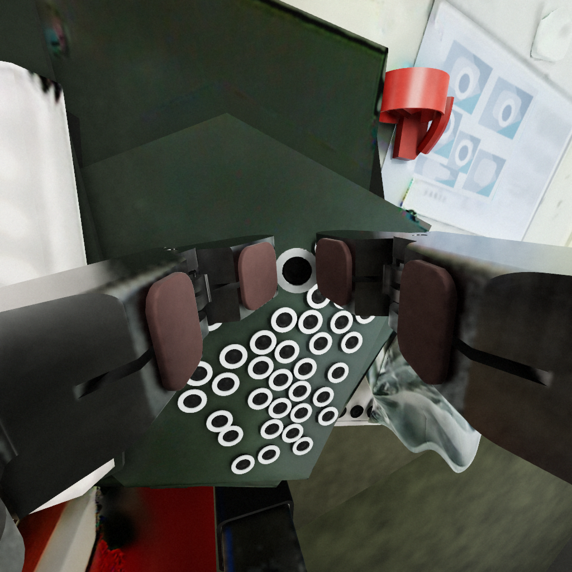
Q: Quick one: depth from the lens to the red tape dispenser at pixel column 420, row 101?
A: I'd say 244 mm.
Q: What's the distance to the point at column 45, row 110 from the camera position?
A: That's 135 mm.
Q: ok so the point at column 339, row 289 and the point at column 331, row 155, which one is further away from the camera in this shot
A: It's the point at column 331, row 155.
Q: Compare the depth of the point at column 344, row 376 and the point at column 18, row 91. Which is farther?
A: It would be the point at column 344, row 376.
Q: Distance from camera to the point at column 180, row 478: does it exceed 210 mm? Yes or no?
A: Yes.
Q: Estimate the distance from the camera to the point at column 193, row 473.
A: About 286 mm.
